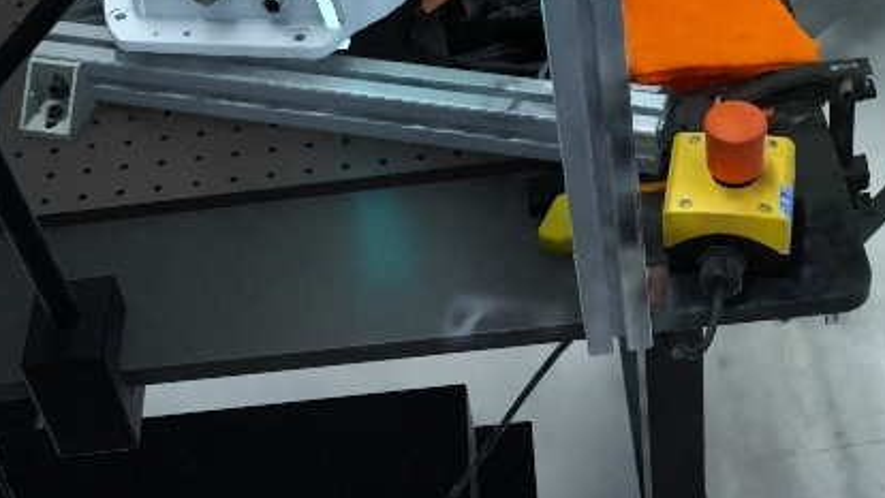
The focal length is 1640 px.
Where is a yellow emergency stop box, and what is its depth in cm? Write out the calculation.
Location: (738, 204)
Endpoints: (665, 195), (792, 202)
Size in pixels = √((792 − 665)² + (202 − 195)²) = 127 px
Real size ≈ 7.7 cm
Distance from the camera = focal length × real size / size in pixels = 1640 × 7.7 / 127 = 99.4 cm
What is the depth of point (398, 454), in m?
1.612
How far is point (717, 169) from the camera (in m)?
0.992
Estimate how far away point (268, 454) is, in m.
1.623
